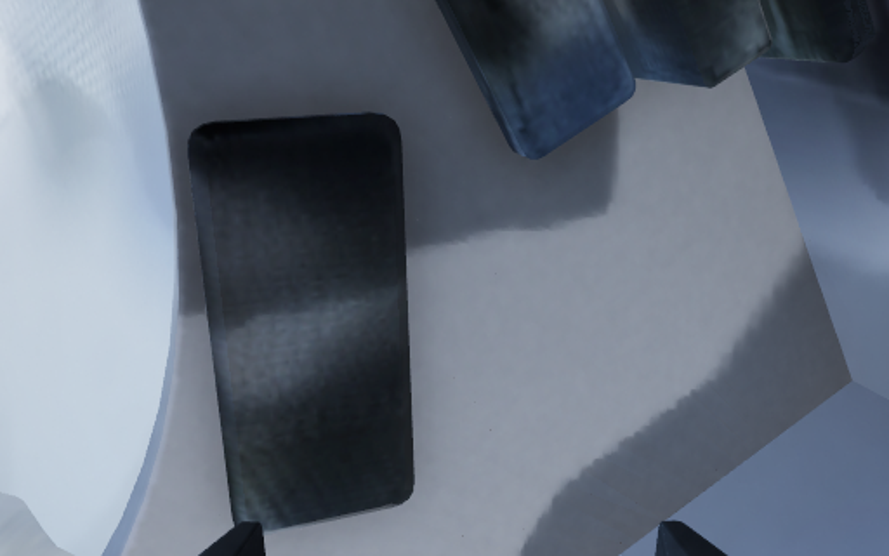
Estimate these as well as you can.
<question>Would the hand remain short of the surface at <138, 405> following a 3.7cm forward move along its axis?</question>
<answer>Yes.</answer>
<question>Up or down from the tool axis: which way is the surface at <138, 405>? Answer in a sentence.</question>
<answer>It's down in the gripper's frame.</answer>
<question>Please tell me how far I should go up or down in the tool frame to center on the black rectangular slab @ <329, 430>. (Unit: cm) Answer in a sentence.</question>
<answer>The gripper should go 1.9cm down.</answer>
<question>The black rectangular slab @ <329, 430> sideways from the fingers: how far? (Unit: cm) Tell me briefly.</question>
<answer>Roughly 2.8cm to the left.</answer>
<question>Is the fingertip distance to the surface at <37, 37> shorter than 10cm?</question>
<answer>No.</answer>
